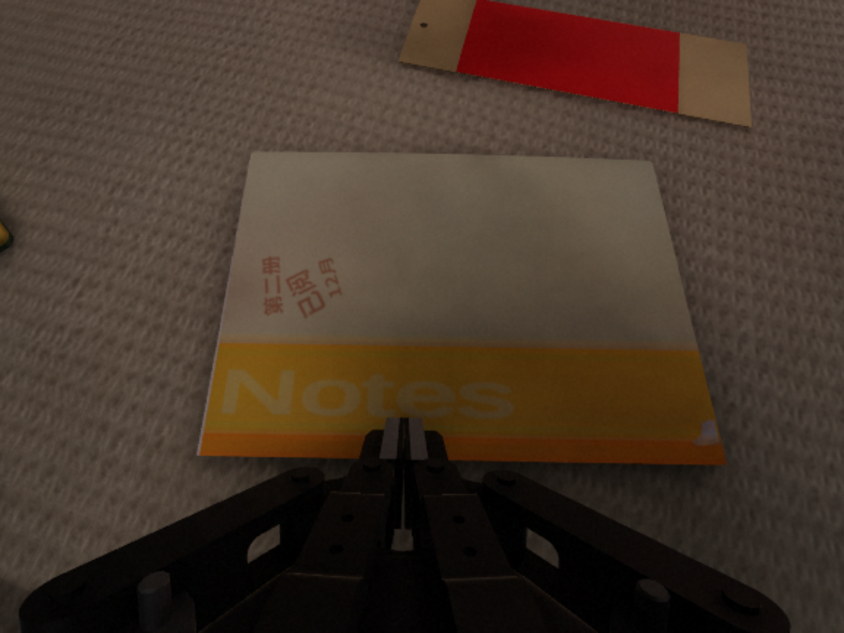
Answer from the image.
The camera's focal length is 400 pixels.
1. From the jaws, how far left or right is the red bookmark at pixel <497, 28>, in inches? Digits only. Positive means left.
-2.3
2. how far sideways is the notebook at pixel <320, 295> from the tool tip
In inches, please. Digits only. Count left as positive.
1.5
3. How far are the gripper fingertips from the spot at pixel <487, 422>, in inches? Digits only.
1.5
